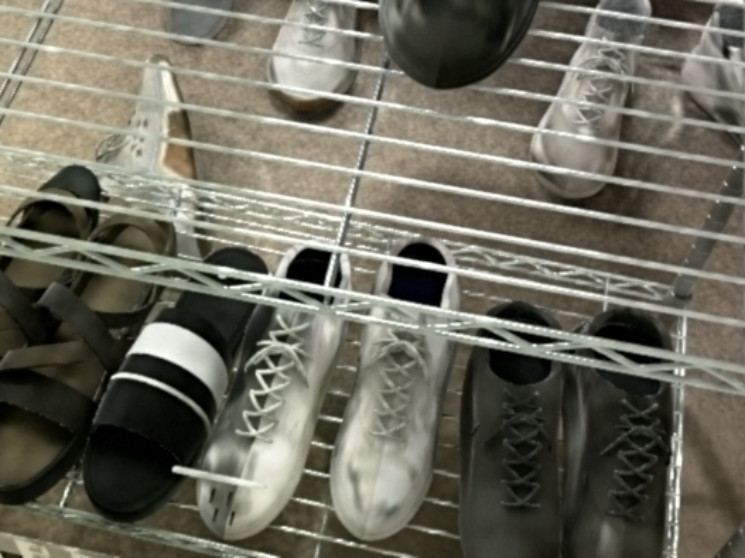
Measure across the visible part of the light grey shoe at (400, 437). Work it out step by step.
Actual span ≈ 9.4 cm
Edges: (340, 426), (438, 445)
Span in the image = √((438 - 340)² + (445 - 426)²) = 100 px
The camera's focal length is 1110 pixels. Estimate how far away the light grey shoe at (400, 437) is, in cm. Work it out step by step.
Depth = focal length × actual span / span in the image = 1110 × 9.4 / 100 = 104.3 cm
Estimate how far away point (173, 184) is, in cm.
124.4
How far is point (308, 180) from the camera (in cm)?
144.2
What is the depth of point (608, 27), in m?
1.511
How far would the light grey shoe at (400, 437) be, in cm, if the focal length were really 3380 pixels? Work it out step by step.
Depth = focal length × actual span / span in the image = 3380 × 9.4 / 100 = 317.7 cm
